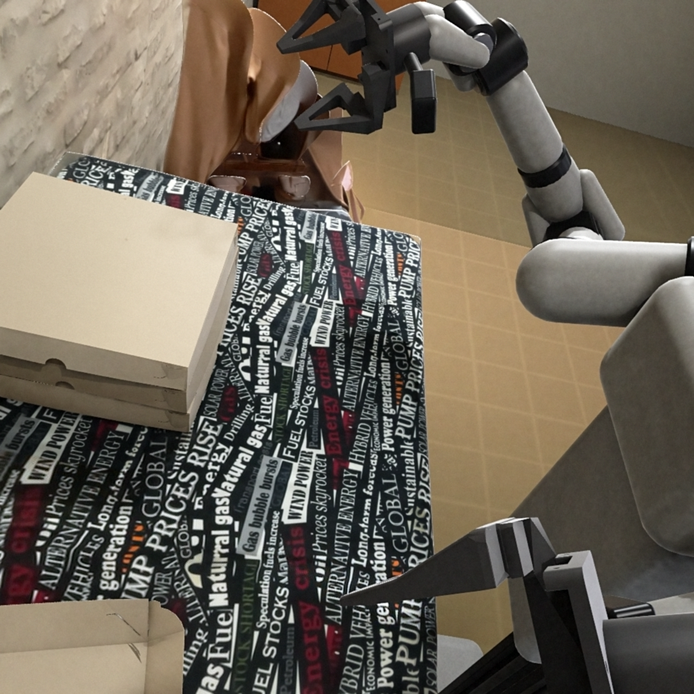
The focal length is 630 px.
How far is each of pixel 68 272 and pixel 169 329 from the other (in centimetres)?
17.0

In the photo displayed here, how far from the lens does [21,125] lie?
3.557 feet

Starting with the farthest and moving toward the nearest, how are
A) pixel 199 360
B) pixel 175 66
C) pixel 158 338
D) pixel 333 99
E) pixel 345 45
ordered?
pixel 175 66, pixel 199 360, pixel 158 338, pixel 333 99, pixel 345 45

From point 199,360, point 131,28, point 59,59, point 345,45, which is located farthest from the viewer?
point 131,28

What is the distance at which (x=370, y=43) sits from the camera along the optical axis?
62.7 cm

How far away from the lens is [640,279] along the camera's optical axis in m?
0.567

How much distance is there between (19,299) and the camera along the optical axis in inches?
32.34

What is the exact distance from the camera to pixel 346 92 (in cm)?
67.6

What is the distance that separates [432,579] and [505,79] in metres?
0.624

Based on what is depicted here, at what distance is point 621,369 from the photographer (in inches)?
20.91

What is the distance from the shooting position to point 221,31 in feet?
4.812

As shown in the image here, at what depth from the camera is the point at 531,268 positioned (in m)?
0.610

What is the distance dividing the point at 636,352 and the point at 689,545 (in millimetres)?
153

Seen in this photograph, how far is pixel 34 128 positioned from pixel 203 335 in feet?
1.910

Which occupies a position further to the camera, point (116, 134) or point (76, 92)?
point (116, 134)

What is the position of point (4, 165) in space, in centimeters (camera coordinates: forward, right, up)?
(105.5, -57.5, 30.4)

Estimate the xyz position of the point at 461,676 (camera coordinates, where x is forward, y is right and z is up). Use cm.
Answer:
(106.6, 19.5, -55.9)

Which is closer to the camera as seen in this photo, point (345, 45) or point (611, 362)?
point (611, 362)

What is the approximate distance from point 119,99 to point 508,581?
145.1cm

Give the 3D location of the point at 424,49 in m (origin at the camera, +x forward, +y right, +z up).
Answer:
(0.619, 0.076, 0.293)

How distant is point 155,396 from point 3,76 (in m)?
0.582

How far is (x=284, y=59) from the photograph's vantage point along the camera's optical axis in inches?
60.72
